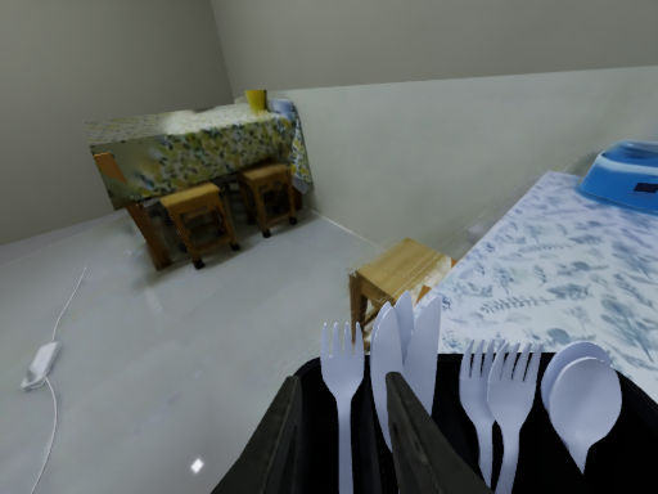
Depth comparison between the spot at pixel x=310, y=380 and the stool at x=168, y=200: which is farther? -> It's the stool at x=168, y=200.
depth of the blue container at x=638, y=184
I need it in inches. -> 19.2in or so.
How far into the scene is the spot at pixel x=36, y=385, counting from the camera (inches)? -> Approximately 37.6in.
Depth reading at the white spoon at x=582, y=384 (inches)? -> That's 4.9in.
